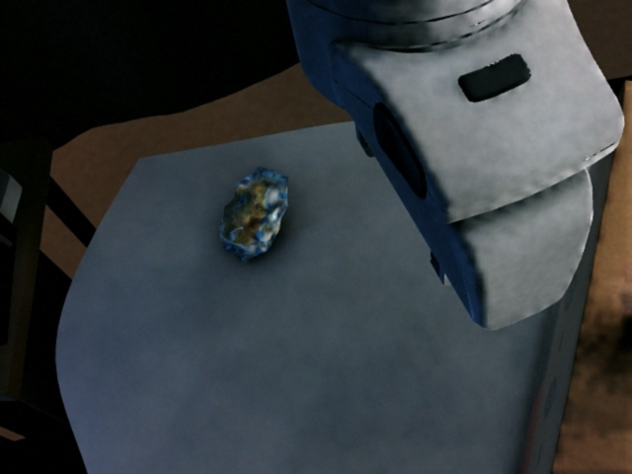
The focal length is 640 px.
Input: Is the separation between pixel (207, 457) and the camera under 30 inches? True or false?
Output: true
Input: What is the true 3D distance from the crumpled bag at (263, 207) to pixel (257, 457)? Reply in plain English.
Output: Going straight from the crumpled bag at (263, 207) to pixel (257, 457) covers 6.9 inches.
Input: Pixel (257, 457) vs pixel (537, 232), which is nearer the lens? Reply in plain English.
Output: Checking pixel (257, 457) against pixel (537, 232), the one with less depth is pixel (537, 232).
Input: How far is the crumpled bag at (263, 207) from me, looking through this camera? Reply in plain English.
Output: The picture puts the crumpled bag at (263, 207) at a depth of 18.7 inches.
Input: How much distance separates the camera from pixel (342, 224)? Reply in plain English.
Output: In camera coordinates, pixel (342, 224) has a depth of 19.9 inches.
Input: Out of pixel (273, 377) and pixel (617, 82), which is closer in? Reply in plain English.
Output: In the depth comparison of pixel (273, 377) and pixel (617, 82), the closer one is pixel (273, 377).
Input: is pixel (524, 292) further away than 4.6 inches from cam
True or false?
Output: true
